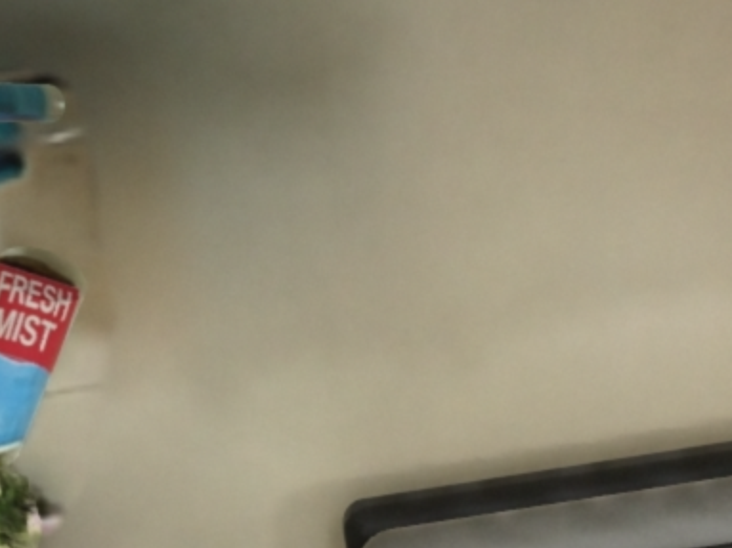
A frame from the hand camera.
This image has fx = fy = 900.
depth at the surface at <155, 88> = 90.3 centimetres
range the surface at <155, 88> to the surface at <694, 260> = 57.2 centimetres
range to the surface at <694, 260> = 94.6 centimetres
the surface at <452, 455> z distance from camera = 95.1 centimetres
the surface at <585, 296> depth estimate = 94.4 centimetres
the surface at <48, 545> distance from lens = 93.7 centimetres
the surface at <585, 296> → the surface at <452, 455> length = 21.6 centimetres
